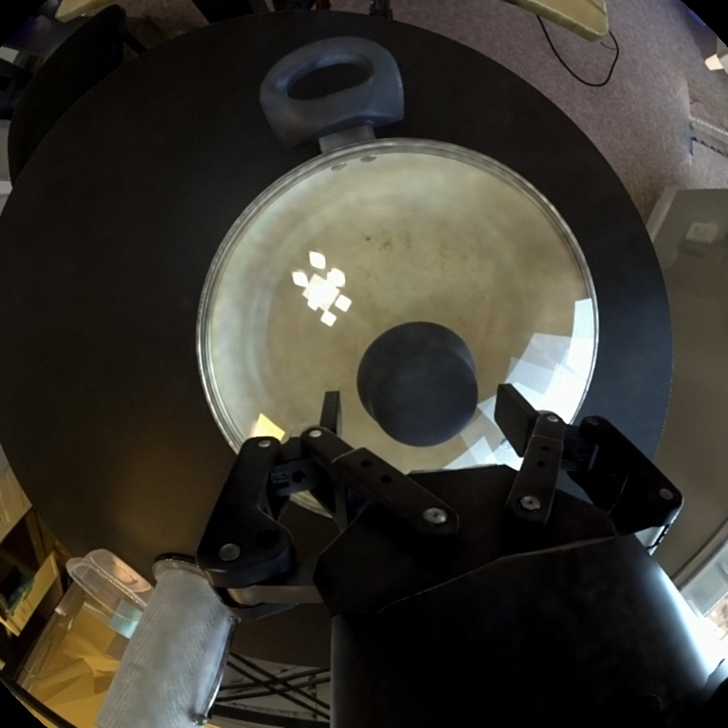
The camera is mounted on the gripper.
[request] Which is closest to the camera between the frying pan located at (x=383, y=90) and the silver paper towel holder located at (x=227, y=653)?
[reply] frying pan
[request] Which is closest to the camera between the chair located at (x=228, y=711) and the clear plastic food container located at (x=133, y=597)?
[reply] clear plastic food container
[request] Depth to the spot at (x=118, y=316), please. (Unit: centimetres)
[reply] 25.5
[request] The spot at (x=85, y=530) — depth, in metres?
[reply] 0.370
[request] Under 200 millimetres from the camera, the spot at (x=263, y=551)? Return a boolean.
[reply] True
